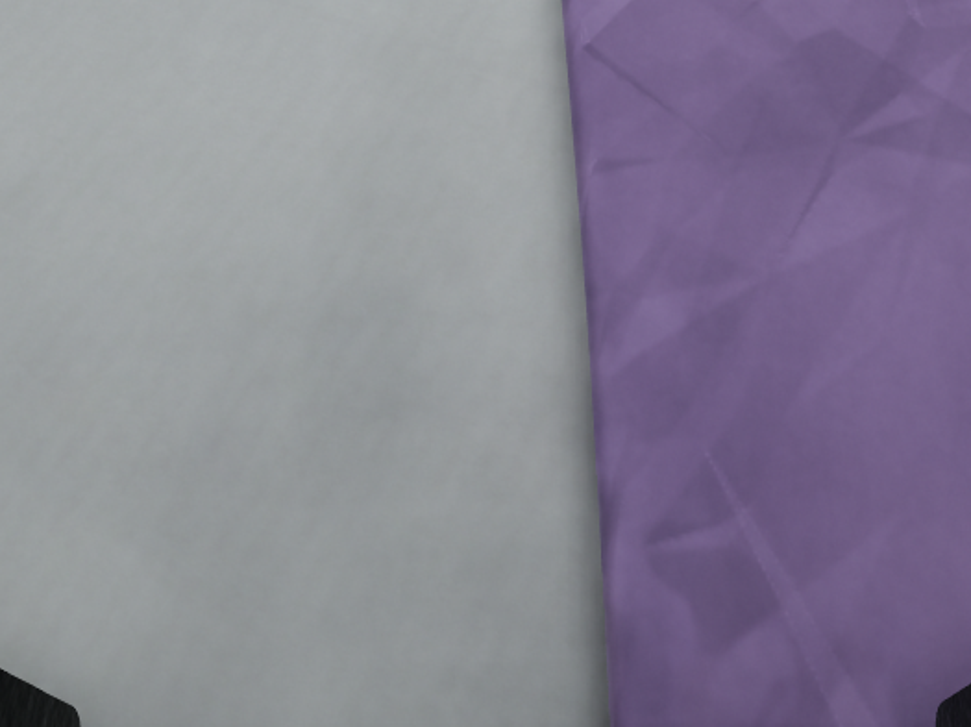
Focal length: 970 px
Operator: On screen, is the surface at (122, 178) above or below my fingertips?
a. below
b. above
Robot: b
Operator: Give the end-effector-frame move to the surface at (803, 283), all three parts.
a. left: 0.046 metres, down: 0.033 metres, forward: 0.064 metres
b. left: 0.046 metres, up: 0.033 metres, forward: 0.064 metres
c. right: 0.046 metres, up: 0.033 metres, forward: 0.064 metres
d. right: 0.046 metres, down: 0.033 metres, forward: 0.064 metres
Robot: c
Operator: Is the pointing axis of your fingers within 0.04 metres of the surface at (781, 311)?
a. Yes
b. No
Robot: b
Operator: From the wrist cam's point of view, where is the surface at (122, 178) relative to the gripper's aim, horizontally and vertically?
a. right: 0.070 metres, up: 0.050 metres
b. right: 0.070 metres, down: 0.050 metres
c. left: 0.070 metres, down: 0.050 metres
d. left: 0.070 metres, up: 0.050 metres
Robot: d
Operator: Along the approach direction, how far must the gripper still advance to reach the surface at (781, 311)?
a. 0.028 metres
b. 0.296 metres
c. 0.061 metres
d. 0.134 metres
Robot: c
